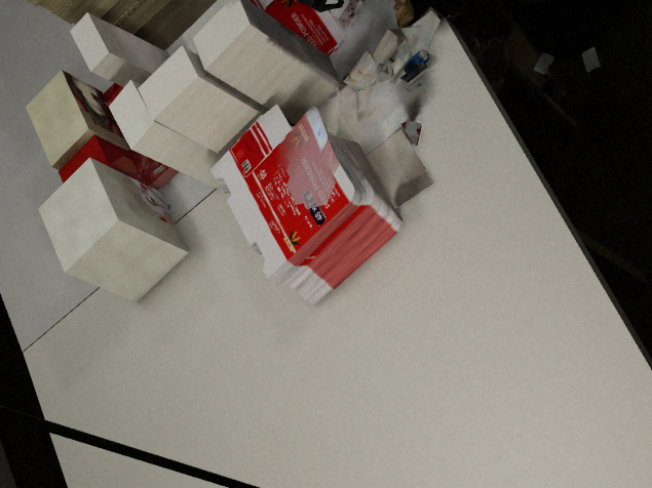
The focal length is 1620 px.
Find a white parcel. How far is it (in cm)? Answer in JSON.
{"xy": [122, 247], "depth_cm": 350.3}
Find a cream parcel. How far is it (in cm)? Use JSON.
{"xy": [66, 128], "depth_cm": 370.1}
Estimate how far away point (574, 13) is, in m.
4.05
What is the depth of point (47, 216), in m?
3.58
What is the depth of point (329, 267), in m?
3.27
